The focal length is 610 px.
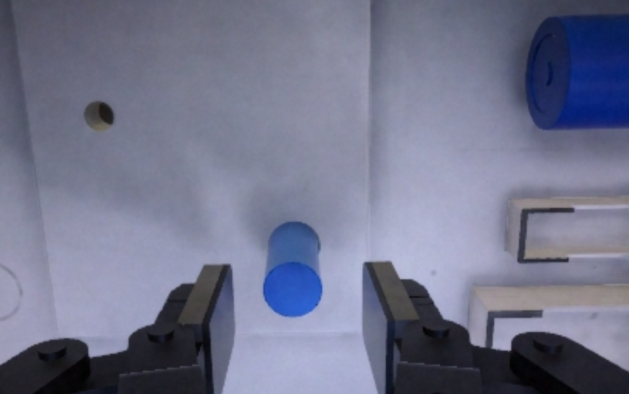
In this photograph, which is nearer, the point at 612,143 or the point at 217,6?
the point at 217,6

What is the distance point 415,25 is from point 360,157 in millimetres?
45

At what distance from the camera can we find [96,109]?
19.7 cm

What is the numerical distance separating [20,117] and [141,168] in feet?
0.154

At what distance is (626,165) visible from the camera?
208 millimetres

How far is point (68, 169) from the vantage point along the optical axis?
18.9 centimetres

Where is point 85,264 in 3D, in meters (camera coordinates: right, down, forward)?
(-0.075, 0.022, 0.197)

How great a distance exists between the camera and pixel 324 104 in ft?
0.612

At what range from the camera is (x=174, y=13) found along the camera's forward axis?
7.03 inches

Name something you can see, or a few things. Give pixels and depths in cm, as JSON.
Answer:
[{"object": "blue peg", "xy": [296, 244], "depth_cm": 17.6}, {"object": "large blue cylinder", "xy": [628, 93], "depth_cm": 17.0}]

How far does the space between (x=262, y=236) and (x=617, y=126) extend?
11.0 cm

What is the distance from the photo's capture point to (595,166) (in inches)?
8.19

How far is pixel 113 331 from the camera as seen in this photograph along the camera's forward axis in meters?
0.203

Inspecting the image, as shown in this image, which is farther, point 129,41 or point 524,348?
point 129,41

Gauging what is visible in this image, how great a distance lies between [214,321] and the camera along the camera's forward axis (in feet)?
0.411

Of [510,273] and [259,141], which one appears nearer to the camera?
[259,141]

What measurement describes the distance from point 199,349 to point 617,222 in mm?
160

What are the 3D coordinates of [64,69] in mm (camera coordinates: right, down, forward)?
(-75, -39, 181)
